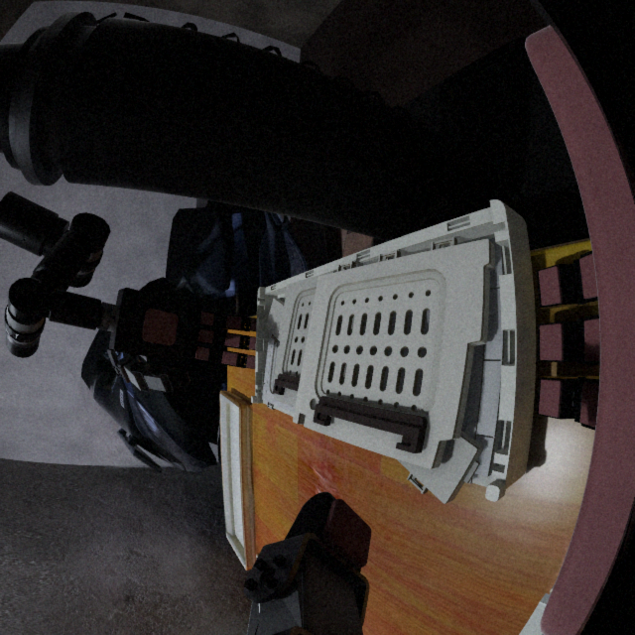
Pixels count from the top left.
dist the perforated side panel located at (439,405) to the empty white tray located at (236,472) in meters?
around 0.750 metres
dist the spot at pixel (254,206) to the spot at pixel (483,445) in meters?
around 0.298 metres
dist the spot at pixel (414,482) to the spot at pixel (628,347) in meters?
around 0.282 metres
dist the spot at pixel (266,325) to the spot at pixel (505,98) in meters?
around 0.611 metres
